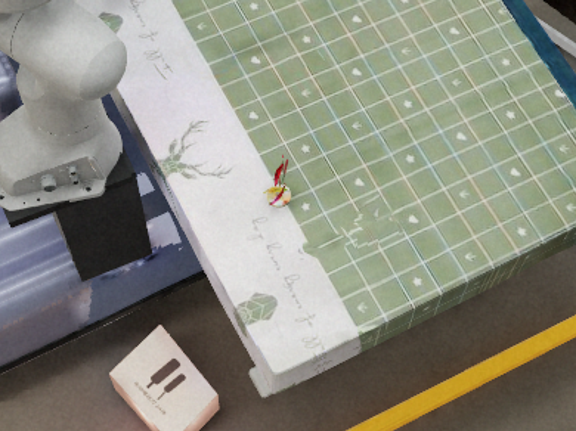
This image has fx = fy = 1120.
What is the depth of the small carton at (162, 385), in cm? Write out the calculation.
Real span ≈ 21.6 cm
Endpoints: (133, 351), (200, 428)
Span in the image = √((200 - 133)² + (428 - 351)²) = 102 px
Depth = focal length × real span / span in the image = 1120 × 21.6 / 102 = 237.2 cm
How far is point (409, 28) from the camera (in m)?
1.979
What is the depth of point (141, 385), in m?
2.324
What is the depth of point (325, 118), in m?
1.894
